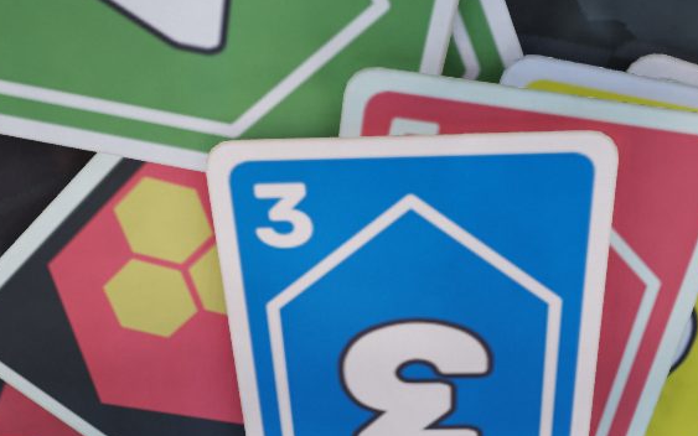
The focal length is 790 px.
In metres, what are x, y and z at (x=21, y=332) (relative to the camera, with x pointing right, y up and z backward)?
(-0.053, -0.019, -0.130)

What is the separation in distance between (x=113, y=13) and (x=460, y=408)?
7.8cm

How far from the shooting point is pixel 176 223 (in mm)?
119

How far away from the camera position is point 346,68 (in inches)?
4.15

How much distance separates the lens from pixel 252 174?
10.9 centimetres

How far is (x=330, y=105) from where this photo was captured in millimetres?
108

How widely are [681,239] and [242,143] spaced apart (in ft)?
0.209

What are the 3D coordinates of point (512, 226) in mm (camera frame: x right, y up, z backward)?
(23, -1, -110)

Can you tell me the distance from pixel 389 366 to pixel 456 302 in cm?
1.5

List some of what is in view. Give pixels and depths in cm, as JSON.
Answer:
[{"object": "blue card", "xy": [368, 285], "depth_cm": 11.5}]

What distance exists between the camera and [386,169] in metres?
0.107

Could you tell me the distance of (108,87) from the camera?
109 mm

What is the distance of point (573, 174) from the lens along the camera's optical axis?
0.106 meters

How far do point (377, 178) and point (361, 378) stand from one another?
0.034 m

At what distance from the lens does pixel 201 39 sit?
105mm
